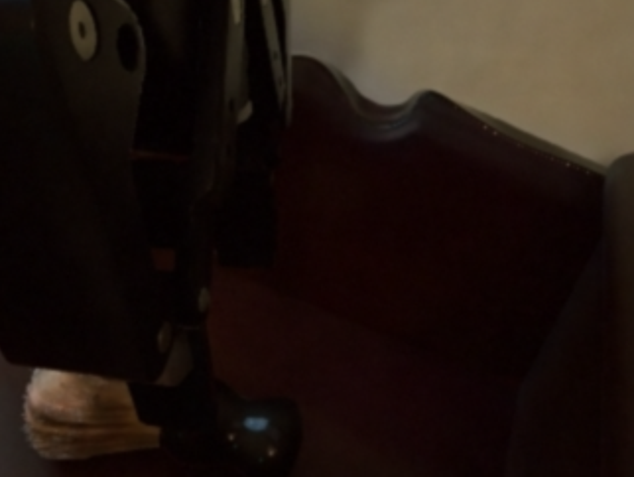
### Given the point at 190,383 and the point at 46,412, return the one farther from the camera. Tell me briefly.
The point at 46,412 sits farther back.

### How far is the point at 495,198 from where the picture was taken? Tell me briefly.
225 millimetres, roughly.

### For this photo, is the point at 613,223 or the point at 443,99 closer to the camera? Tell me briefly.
The point at 613,223 is closer to the camera.

